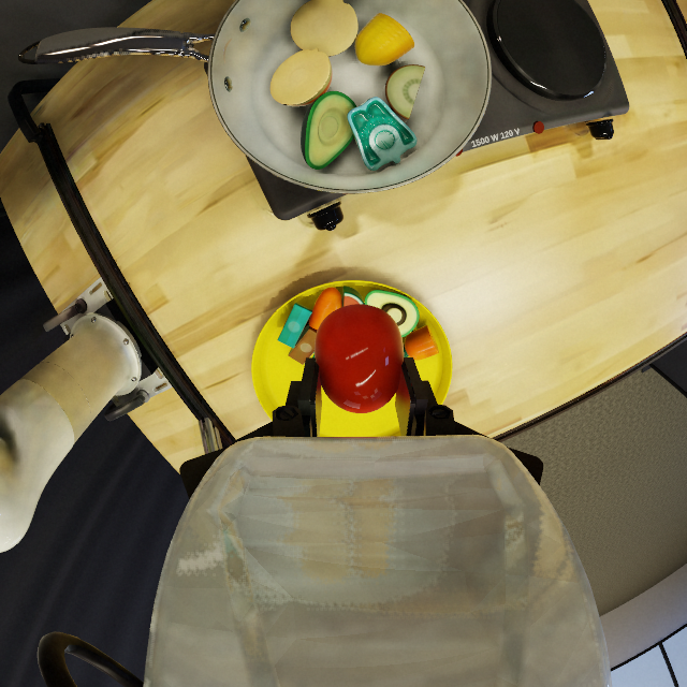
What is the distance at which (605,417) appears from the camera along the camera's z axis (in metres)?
1.463

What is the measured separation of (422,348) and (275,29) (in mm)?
352

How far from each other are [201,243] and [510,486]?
15.39 inches

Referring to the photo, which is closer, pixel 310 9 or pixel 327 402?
pixel 310 9

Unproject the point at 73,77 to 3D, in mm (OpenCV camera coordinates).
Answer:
(-349, -344, 265)

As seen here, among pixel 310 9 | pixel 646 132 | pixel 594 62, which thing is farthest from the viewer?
pixel 646 132

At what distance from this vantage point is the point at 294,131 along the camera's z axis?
257 mm

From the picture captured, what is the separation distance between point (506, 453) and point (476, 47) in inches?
9.76

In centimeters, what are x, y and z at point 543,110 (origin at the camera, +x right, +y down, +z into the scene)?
(19.6, -22.8, 25.2)

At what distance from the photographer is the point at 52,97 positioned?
27.1 centimetres

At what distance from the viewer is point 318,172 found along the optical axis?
0.864ft

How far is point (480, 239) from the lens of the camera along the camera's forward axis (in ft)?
1.225

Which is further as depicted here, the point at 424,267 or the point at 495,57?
the point at 424,267

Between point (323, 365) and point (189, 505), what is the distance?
96mm

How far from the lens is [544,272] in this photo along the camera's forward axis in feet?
1.272

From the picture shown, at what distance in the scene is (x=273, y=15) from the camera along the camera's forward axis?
182mm

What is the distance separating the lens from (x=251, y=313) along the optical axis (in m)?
0.414
